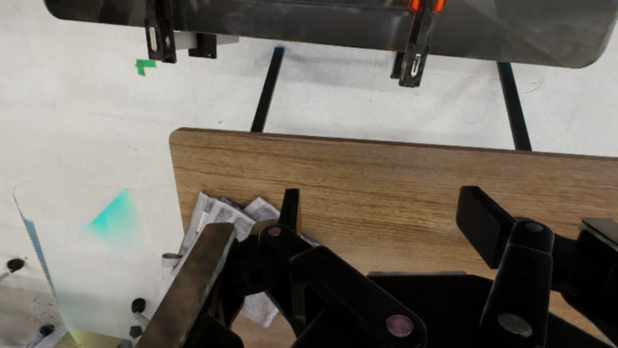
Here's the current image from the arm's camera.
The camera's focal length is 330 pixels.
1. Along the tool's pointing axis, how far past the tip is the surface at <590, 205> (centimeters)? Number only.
19.0
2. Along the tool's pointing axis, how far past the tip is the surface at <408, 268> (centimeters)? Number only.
22.1
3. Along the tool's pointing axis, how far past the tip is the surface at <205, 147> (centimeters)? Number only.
25.2
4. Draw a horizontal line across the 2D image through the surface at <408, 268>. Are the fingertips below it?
no
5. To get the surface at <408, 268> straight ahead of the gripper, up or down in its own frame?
down
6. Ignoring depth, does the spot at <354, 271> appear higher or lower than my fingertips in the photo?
lower
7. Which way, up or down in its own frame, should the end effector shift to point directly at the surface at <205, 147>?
down
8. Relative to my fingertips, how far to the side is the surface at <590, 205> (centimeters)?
right 29.2
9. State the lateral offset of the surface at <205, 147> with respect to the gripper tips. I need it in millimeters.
left 174
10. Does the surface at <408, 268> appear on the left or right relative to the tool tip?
right
